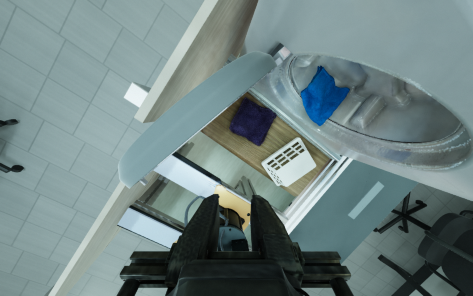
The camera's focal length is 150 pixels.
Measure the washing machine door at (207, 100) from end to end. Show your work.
Real size ≈ 17.1 cm
Edges: (120, 180), (262, 52)
Size in the image = √((262 - 120)² + (180 - 52)²) = 191 px
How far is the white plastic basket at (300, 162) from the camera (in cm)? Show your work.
Real size ≈ 14.0 cm
Edges: (270, 177), (308, 150)
Size in the image = √((308 - 270)² + (177 - 150)²) = 47 px
Depth = focal length · real size / size in the image = 150 · 14.0 / 47 = 44.7 cm
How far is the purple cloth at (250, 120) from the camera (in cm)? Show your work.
Real size ≈ 10.8 cm
Edges: (236, 113), (268, 129)
Size in the image = √((268 - 236)² + (129 - 113)²) = 36 px
Depth = focal length · real size / size in the image = 150 · 10.8 / 36 = 45.0 cm
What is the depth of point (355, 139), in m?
0.33
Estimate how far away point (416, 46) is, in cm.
9.2
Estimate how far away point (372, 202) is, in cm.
73.7
